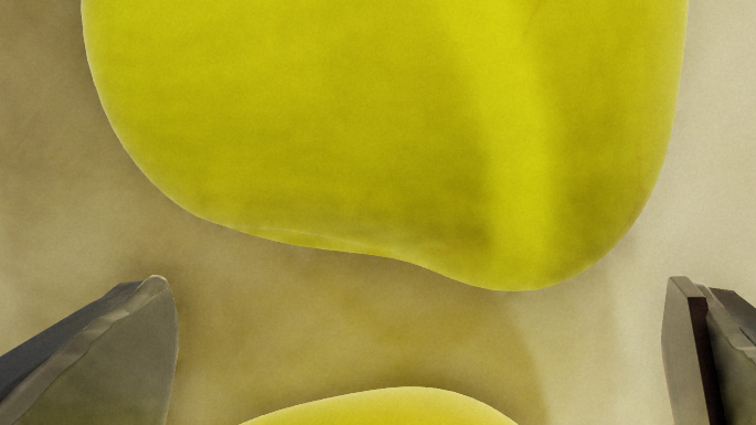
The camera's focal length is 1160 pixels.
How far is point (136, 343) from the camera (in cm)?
13.2
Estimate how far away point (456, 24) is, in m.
0.106
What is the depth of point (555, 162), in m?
0.111
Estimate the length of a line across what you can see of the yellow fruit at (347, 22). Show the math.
Physical size ≈ 6.1 cm
Edges: (80, 5), (685, 45)
Size in the image = √((685 - 80)² + (45 - 5)²) = 606 px
